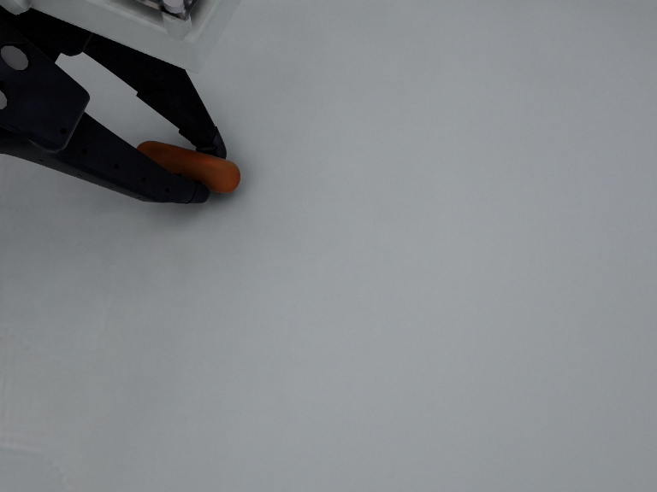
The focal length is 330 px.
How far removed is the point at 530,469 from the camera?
0.435ft

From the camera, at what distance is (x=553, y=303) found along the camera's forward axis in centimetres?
14.7

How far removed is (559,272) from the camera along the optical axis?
15.1cm

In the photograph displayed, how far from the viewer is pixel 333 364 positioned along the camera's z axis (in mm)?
140

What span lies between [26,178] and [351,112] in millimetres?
158

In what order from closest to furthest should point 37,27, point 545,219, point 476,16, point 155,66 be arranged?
point 37,27
point 155,66
point 545,219
point 476,16

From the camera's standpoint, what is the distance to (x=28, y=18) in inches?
2.79

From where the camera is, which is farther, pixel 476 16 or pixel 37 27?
pixel 476 16

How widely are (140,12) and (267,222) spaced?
9.7 centimetres

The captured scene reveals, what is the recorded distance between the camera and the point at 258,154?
0.161 meters

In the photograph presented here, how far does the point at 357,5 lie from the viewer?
182 mm

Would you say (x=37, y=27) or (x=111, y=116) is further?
(x=111, y=116)

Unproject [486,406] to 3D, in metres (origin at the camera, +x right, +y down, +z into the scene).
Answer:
(0.066, 0.067, 0.137)

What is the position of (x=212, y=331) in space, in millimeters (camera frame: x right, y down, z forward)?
(-50, 37, 142)

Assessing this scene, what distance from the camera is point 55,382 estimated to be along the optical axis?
0.447ft

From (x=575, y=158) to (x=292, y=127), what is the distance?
14.0 cm

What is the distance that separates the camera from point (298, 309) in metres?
0.145

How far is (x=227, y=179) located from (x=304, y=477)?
12.4cm

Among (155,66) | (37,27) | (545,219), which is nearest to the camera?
(37,27)

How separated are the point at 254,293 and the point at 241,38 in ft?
0.444

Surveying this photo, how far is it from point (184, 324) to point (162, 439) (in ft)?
0.148

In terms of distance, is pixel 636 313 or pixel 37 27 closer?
pixel 37 27

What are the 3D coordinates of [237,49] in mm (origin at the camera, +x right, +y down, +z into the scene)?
(-48, -103, 174)
